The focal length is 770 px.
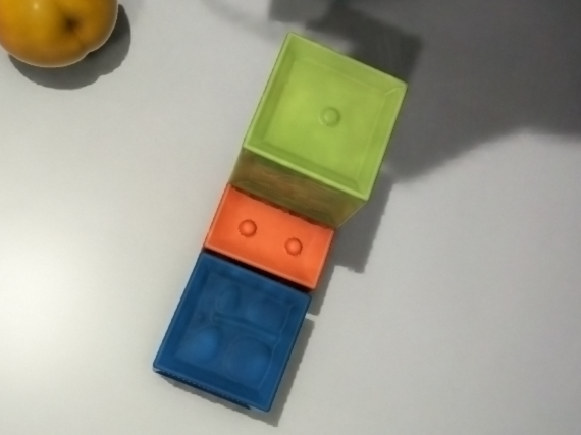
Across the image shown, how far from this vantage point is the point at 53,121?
392mm

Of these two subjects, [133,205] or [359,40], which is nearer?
[133,205]

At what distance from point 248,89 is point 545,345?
0.693 feet

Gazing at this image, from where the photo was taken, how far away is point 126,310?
37.8 cm

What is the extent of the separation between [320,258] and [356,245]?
65 millimetres

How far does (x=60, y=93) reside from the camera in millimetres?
396

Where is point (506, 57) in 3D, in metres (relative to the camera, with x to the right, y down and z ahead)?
(0.125, -0.093, 0.449)

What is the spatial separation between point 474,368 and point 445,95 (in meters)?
0.152

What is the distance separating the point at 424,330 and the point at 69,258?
7.26 inches

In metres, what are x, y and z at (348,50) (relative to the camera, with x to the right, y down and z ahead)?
(0.032, -0.093, 0.432)

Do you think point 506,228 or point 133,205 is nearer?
point 133,205

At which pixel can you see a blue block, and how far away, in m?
(252, 318), 0.337 m

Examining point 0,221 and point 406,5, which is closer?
point 0,221

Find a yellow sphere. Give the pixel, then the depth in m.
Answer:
[56, 4], 0.349 m

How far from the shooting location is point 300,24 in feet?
1.409

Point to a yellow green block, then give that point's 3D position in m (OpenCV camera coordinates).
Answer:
(302, 130), at (0.005, -0.034, 0.303)

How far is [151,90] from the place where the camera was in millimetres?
405

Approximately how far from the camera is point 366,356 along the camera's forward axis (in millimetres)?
395

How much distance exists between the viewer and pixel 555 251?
428mm

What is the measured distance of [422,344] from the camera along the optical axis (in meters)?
0.402
